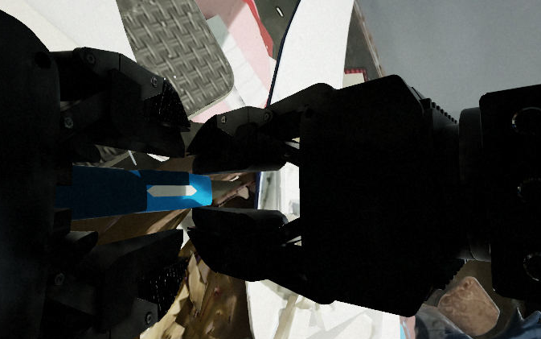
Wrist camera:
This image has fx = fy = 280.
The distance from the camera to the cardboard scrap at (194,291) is 15.0 in.
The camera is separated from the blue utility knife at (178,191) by 7.6 in.
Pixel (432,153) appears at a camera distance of 3.3 in.
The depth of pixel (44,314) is 4.2 in.
